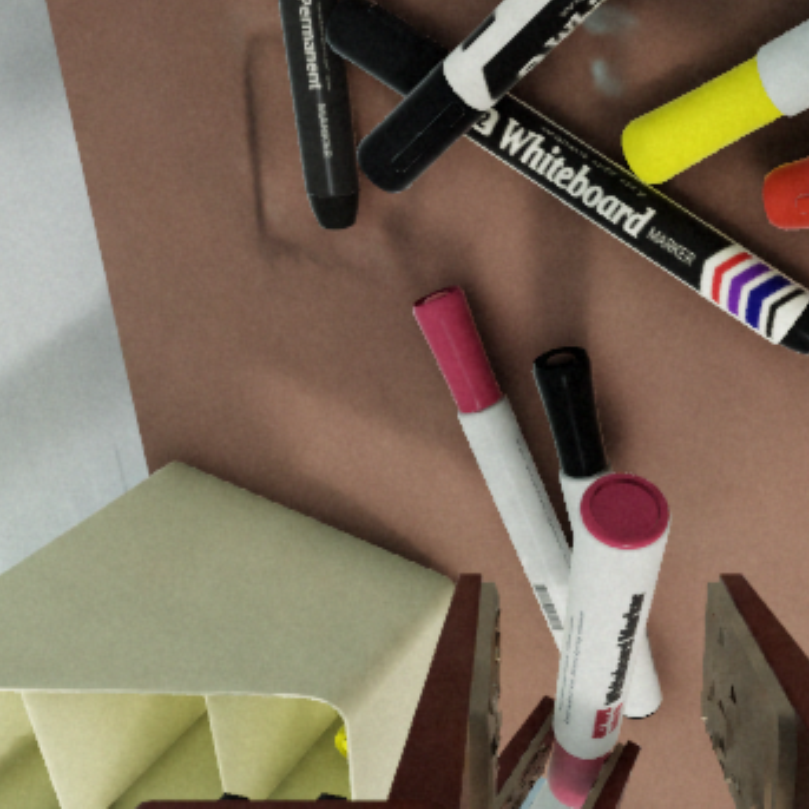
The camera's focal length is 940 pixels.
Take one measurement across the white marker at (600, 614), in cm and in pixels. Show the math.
True size ≈ 1.5 cm
Endpoints: (566, 611), (646, 620)
Size in pixels = √((646 - 566)² + (620 - 611)²) = 81 px
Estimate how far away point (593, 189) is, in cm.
22.8
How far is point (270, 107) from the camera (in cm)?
28.7
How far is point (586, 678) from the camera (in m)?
0.192
